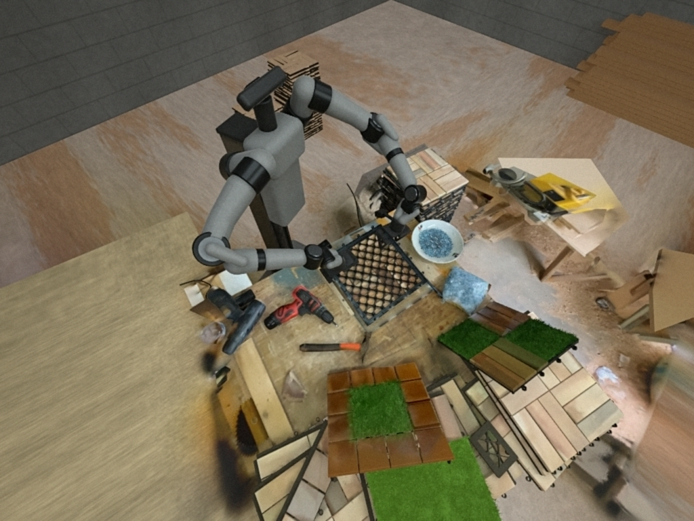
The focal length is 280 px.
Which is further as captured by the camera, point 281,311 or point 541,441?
point 281,311

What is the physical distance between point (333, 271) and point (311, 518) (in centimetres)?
67.8

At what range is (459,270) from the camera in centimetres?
117.5

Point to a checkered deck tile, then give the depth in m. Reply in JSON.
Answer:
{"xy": [527, 350], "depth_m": 0.870}

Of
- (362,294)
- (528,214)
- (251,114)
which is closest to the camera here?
(362,294)

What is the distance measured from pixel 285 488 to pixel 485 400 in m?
0.633

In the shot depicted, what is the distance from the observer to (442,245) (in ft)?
4.056

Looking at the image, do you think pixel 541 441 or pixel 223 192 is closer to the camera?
pixel 223 192

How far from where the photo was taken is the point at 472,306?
1.090m

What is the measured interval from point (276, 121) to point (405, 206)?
20.13 inches

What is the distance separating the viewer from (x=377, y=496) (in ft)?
2.379

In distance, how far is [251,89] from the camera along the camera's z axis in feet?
2.408

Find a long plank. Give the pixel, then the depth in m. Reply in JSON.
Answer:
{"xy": [263, 387], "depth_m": 0.939}

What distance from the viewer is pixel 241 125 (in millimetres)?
941

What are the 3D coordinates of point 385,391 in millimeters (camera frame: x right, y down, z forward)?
(119, 399, 859)

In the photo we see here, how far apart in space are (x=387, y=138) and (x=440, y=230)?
1.632ft

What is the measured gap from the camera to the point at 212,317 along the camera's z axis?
1.044 meters

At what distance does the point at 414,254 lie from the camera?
4.014 ft

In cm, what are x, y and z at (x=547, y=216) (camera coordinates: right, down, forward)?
(118.2, -25.8, 166.0)
